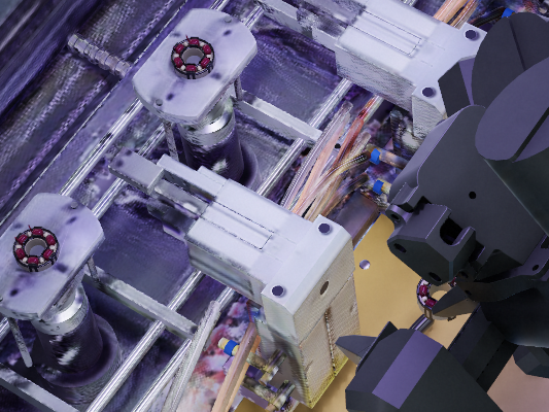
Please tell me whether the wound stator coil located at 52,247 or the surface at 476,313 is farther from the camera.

The wound stator coil located at 52,247.

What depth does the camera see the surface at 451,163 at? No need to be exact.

About 0.9m.

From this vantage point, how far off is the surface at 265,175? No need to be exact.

About 1.5m.

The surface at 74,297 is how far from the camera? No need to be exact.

About 1.4m.

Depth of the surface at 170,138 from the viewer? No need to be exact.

About 1.4m.

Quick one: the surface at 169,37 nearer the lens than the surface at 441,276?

No.

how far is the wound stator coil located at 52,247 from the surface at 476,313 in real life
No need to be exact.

About 0.4m.

